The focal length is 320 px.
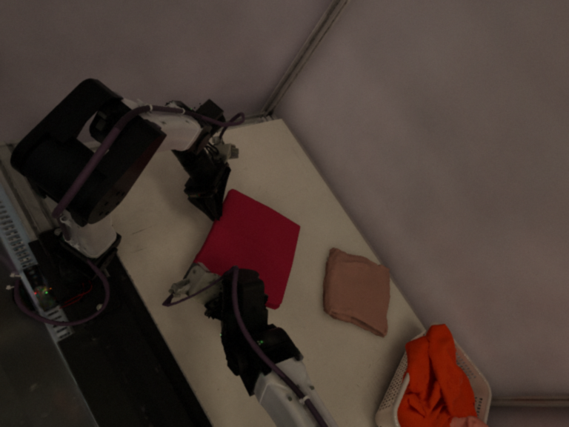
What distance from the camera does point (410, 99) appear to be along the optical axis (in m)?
0.87

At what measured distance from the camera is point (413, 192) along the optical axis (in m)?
0.95

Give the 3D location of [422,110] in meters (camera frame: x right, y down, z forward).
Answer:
(0.371, -0.277, 0.858)

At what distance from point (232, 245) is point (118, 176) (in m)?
0.40

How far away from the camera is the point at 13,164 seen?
0.32m

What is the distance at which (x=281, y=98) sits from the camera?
1.15 meters

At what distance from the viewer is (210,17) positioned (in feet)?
2.29

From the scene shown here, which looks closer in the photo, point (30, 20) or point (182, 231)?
point (30, 20)

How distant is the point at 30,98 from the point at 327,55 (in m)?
0.78

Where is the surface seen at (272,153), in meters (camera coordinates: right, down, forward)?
(-0.041, -0.199, 1.065)

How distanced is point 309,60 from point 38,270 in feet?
3.00

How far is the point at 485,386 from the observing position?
3.044 feet

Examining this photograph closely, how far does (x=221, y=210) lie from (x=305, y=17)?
1.962 feet

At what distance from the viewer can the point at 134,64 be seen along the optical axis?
2.273 ft

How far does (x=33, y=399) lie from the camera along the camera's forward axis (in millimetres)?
520

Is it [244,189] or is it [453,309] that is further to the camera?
[453,309]

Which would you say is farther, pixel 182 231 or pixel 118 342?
pixel 182 231

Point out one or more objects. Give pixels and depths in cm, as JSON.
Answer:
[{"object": "white plastic basket", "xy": [390, 416], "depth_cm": 75.2}]
